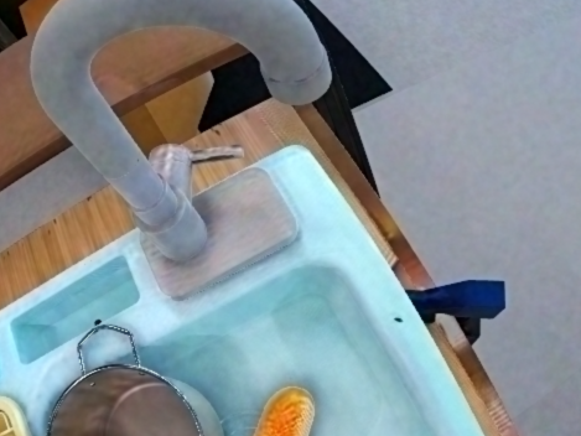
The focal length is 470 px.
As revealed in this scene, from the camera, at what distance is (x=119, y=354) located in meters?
0.245

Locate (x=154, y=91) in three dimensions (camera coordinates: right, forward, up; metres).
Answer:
(-0.100, 0.333, 0.097)

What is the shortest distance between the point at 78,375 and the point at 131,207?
0.376 feet

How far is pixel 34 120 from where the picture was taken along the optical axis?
0.328 metres

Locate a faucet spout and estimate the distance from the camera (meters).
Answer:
[249, 0], 0.108 meters

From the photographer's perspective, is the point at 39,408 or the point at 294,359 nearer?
the point at 39,408

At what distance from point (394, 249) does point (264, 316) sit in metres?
0.118

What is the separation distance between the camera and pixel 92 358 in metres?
0.245

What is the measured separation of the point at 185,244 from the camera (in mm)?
240

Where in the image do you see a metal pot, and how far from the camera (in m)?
(166, 434), 0.275 m

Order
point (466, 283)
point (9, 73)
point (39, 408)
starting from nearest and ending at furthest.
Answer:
point (39, 408)
point (466, 283)
point (9, 73)

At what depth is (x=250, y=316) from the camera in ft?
0.960

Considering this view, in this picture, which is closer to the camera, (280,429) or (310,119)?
(280,429)

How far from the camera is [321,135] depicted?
0.401m

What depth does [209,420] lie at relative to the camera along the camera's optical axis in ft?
0.820

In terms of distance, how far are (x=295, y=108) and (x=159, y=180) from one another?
0.774 ft

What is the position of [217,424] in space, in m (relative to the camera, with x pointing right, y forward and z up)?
(-0.043, 0.262, -0.125)

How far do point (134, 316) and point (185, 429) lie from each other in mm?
86

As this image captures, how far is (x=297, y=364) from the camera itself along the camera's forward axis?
0.954 ft
